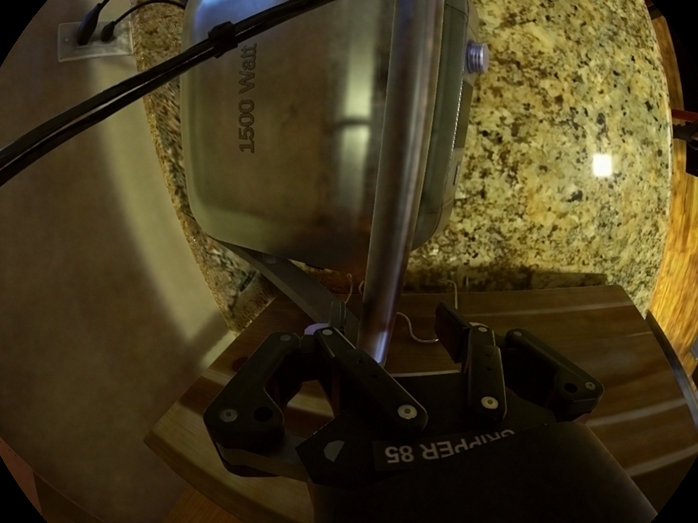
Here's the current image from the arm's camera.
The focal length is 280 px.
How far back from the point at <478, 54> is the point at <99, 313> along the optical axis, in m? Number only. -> 0.057
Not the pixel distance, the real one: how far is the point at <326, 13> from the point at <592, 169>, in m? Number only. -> 0.299
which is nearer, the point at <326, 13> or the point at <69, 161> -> point at <326, 13>
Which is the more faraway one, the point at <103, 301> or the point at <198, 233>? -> point at <198, 233>
